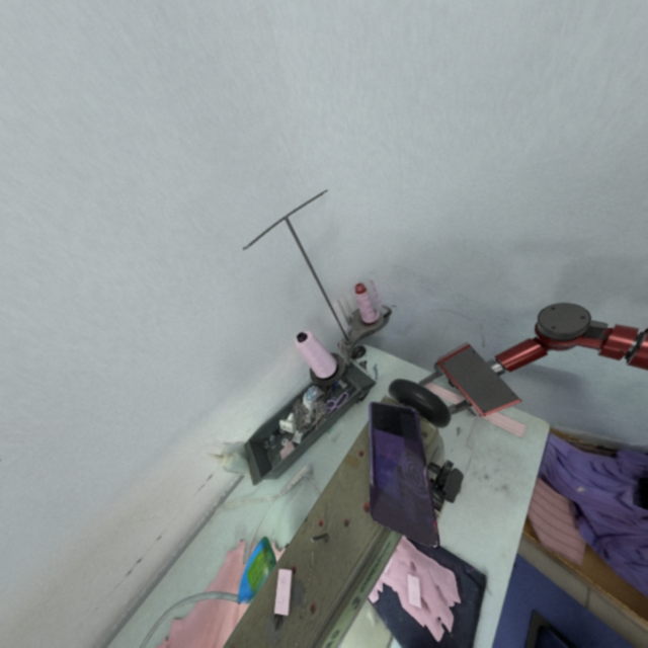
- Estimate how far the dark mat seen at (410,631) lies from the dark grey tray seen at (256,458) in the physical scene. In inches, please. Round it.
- Around 18 inches
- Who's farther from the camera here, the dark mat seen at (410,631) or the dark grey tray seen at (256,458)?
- The dark grey tray
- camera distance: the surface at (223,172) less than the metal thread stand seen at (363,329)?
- Yep
